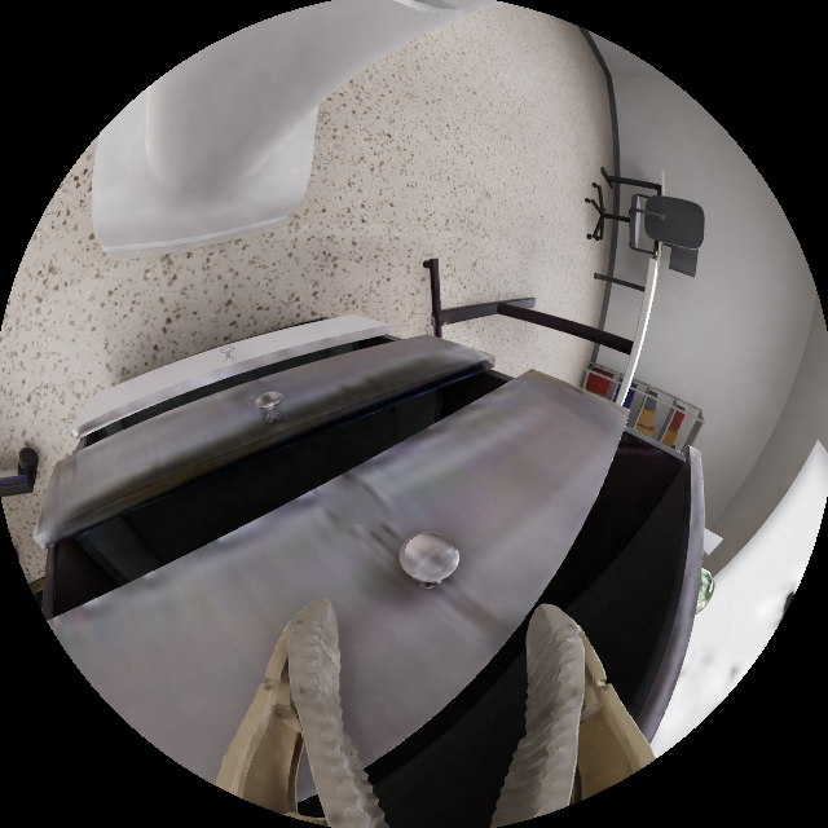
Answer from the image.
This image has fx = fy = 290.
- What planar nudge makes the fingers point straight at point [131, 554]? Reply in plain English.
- Go 365mm to the left and 121mm down.
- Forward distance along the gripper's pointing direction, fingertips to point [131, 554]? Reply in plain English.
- I'd say 91mm.
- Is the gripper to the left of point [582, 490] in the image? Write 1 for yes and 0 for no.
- 1
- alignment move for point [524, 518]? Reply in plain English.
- Move 59mm to the right and 1mm up.
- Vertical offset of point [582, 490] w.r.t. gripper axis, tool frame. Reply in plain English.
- Nudge it 6mm up.
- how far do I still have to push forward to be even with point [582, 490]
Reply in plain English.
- 85mm more.
